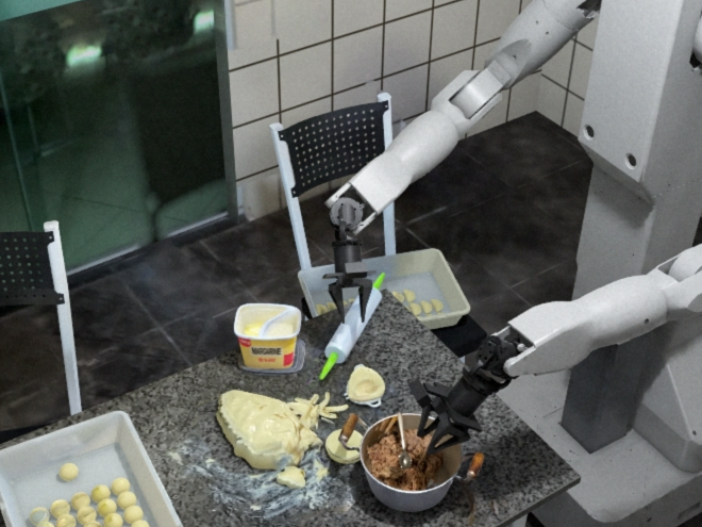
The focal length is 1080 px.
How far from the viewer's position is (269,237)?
12.236 ft

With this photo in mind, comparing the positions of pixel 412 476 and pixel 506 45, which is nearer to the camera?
pixel 412 476

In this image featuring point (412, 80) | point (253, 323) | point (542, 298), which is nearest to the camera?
point (253, 323)

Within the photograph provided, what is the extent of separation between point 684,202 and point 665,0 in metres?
0.486

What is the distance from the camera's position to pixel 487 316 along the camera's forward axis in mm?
3428

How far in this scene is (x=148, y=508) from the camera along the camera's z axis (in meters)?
1.956

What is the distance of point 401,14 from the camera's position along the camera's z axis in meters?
3.699

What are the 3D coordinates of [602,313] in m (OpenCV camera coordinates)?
(0.436, 0.087, 1.874)

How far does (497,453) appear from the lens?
81.71 inches

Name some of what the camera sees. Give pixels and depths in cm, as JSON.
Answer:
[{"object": "metal pot", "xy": [445, 475], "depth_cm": 202.8}, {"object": "chair", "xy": [50, 298], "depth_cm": 242.2}, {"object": "rolling pin", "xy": [340, 350], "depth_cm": 223.1}, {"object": "yellow margarine tub", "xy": [267, 326], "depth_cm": 227.3}]

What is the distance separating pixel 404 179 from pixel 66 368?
0.915 m

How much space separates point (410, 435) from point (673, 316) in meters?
0.533

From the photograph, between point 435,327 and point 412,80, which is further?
point 412,80

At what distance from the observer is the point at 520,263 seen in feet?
11.937

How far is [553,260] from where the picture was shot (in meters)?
3.654

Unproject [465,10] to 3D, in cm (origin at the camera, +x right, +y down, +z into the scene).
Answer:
(40.7, -90.1, 386.6)

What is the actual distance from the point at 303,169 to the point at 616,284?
1.061 meters

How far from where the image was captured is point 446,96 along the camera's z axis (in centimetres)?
234.8
